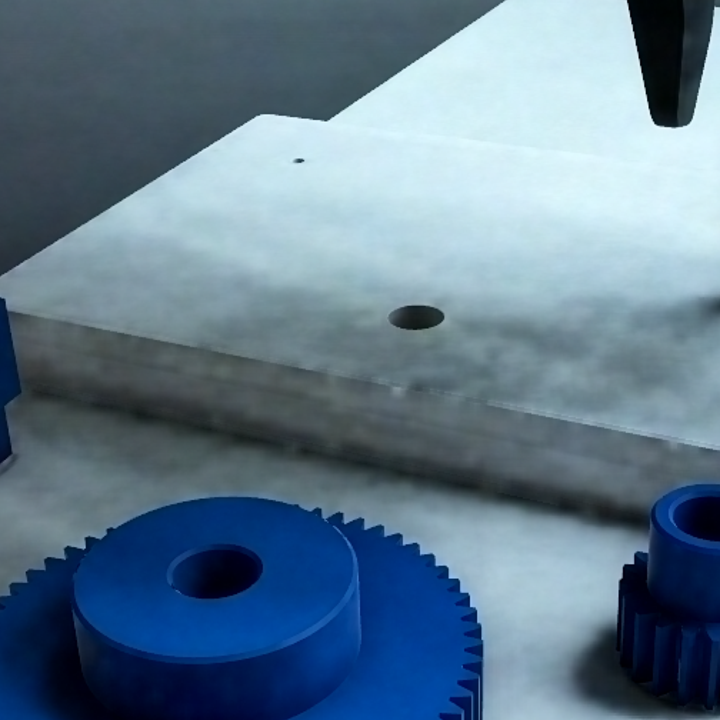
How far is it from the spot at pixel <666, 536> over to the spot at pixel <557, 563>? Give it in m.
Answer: 0.034 metres
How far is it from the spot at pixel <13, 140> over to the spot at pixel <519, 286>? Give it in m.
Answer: 0.184 metres
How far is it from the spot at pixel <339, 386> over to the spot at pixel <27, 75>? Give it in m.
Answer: 0.247 metres
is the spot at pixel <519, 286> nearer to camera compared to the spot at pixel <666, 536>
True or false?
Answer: false
